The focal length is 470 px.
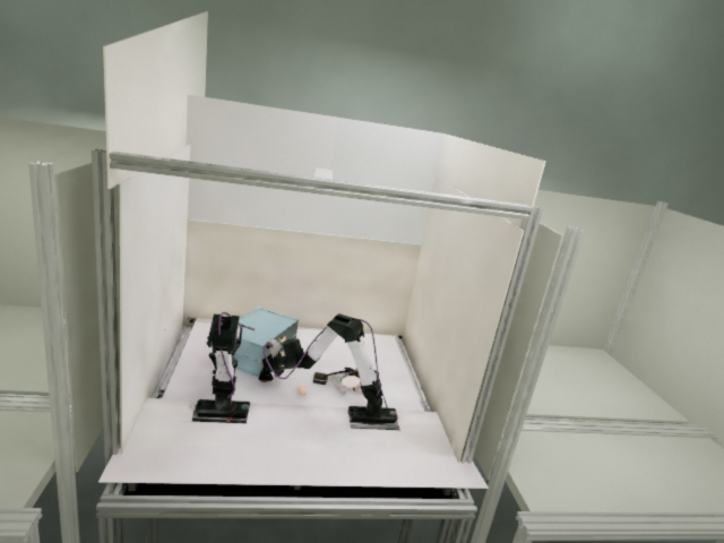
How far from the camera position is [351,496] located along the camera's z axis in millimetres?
1613

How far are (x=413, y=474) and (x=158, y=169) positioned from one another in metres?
1.31

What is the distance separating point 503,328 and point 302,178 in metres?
0.84

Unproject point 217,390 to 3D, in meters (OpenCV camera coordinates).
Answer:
(-0.559, 0.462, 1.809)

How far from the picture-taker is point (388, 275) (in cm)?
259.4

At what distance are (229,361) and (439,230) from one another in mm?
1160

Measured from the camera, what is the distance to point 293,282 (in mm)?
2530

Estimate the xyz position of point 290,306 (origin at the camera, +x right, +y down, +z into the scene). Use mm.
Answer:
(-396, 190, 2577)

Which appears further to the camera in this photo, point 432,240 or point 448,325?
point 432,240

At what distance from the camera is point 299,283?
8.322 feet

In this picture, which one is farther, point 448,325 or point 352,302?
point 352,302

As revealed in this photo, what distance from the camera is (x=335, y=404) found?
2.00 meters

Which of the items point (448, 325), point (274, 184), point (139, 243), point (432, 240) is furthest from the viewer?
point (432, 240)

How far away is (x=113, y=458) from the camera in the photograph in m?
1.53

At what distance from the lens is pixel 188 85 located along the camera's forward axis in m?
2.15

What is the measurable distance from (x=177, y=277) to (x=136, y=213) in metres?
0.84

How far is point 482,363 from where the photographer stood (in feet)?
5.38

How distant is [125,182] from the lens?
1290 millimetres

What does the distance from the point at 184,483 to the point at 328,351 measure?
1.04 meters

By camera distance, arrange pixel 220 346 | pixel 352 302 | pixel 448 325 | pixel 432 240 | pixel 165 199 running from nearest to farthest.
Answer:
pixel 220 346 → pixel 165 199 → pixel 448 325 → pixel 432 240 → pixel 352 302

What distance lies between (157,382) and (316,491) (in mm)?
874

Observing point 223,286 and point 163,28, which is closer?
point 163,28

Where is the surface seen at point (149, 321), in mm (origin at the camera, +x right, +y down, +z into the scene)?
(-799, 190, 1760)
